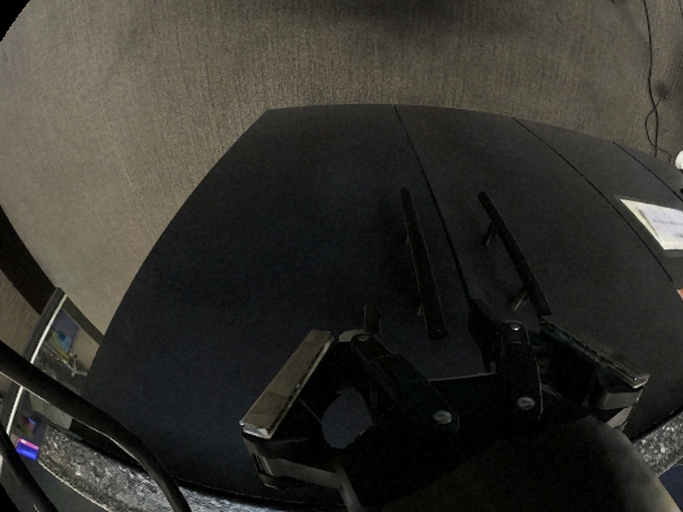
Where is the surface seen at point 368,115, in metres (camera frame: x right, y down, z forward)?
(0.054, -0.298, 0.564)

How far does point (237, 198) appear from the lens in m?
0.337

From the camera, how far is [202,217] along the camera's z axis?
31.2cm

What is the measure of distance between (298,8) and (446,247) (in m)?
0.713

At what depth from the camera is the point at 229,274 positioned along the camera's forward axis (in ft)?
0.796

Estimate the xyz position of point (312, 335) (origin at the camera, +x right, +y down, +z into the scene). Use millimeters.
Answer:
(-12, 33, 116)

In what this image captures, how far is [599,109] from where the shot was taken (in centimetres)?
60.7

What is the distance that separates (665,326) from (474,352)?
0.236 m

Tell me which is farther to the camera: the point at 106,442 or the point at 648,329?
the point at 648,329

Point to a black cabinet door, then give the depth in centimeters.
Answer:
[600, 160], 44.2 centimeters

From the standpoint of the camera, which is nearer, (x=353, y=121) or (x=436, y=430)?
(x=436, y=430)

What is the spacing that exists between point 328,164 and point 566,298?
0.328 metres

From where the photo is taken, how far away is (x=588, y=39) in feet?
1.524

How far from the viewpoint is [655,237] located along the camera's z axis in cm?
25.0

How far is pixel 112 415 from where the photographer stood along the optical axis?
0.145 meters

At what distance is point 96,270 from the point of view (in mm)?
1261

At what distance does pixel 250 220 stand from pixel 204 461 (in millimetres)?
233

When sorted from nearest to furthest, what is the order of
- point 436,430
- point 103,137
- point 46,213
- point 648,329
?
point 436,430
point 648,329
point 103,137
point 46,213
